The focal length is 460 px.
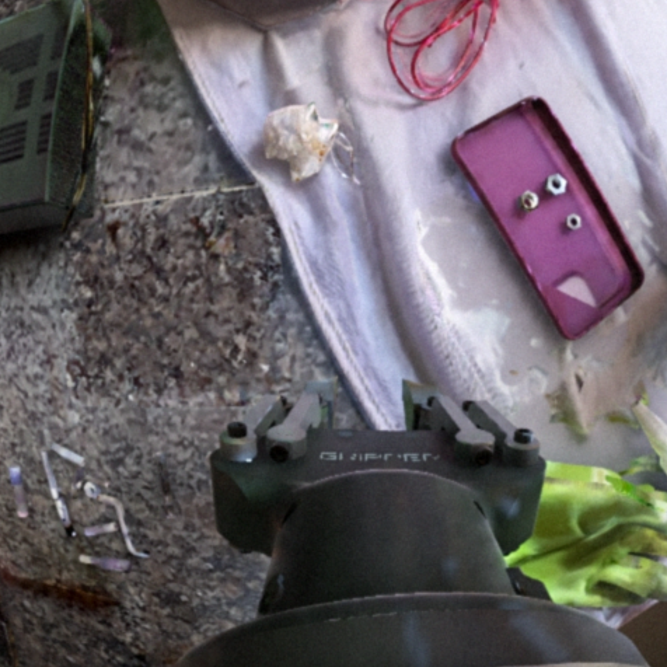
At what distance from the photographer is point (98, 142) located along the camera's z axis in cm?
29.2

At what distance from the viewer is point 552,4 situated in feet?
0.868

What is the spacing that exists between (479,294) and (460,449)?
7.26 inches

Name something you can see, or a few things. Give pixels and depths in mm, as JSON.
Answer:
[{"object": "purple phone case", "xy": [564, 259], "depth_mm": 276}]

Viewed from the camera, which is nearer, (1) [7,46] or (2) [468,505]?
(2) [468,505]

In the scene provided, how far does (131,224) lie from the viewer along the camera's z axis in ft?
0.965

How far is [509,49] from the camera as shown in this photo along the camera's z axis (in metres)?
0.270

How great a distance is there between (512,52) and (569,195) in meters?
0.116

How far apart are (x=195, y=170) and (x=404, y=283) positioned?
0.528 feet

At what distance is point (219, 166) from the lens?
288 millimetres

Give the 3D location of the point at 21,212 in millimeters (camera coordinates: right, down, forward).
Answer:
(-205, -70, 243)

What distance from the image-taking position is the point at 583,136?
10.72 inches

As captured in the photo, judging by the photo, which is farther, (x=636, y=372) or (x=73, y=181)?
(x=636, y=372)

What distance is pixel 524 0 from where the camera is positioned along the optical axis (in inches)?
10.47

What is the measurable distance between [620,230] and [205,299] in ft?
0.942

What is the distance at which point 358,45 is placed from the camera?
10.71 inches

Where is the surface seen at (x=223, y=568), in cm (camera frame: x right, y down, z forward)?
(-8.3, 17.8, 30.8)

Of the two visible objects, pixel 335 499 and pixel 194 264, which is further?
pixel 194 264
